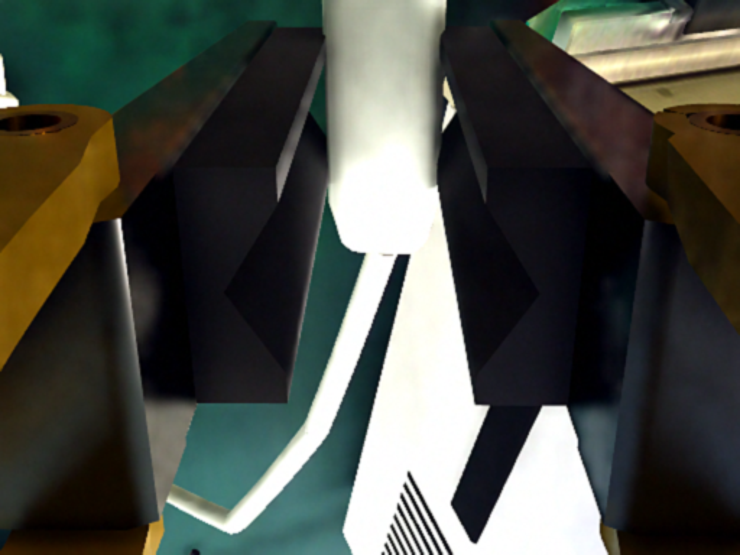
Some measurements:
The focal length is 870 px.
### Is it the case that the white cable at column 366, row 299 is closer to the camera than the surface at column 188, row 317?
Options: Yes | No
No

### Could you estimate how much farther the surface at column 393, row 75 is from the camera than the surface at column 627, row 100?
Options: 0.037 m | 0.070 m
0.037 m

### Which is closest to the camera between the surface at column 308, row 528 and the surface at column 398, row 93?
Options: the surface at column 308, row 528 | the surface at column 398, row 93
the surface at column 398, row 93

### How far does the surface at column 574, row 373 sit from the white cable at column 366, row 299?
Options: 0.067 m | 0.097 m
0.067 m

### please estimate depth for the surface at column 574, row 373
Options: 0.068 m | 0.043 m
0.068 m

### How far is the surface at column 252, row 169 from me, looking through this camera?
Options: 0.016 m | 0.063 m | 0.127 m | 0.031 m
0.063 m

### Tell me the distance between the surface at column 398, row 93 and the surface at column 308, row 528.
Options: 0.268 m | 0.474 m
0.474 m

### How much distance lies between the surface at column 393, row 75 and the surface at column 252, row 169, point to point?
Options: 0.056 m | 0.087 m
0.056 m

